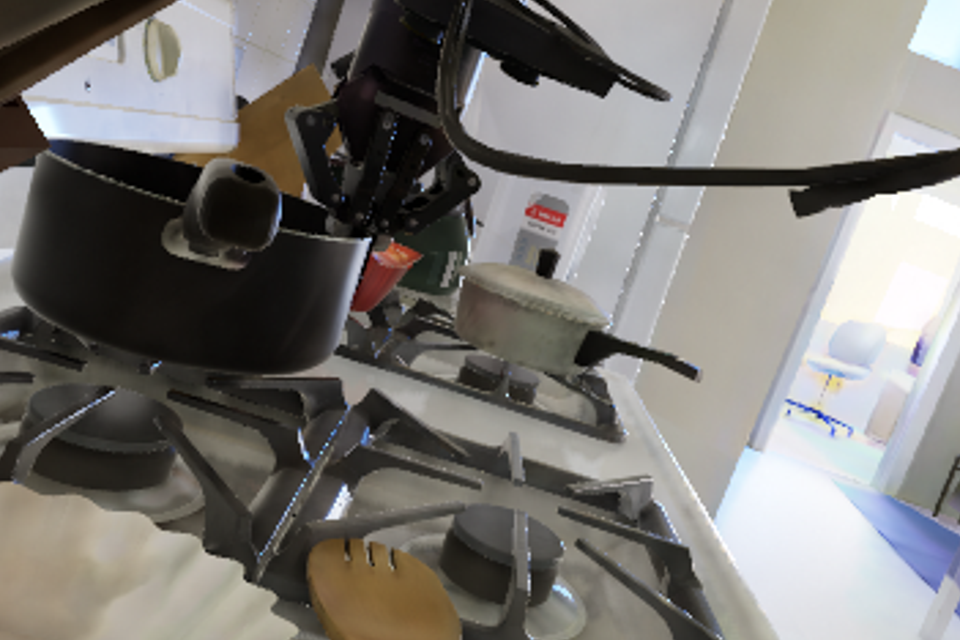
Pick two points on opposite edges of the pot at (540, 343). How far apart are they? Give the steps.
Actual size ≈ 5.5 cm
Edges: (565, 374), (583, 320)
Size in the image = √((583 − 565)² + (374 − 320)²) = 57 px
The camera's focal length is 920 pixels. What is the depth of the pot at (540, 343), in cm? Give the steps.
Depth = focal length × actual size ÷ size in the image = 920 × 5.5 ÷ 57 = 88.8 cm
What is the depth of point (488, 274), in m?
0.86
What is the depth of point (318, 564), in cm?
38.5
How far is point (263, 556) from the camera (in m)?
0.41
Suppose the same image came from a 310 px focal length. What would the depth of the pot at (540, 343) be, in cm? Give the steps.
Depth = focal length × actual size ÷ size in the image = 310 × 5.5 ÷ 57 = 29.9 cm
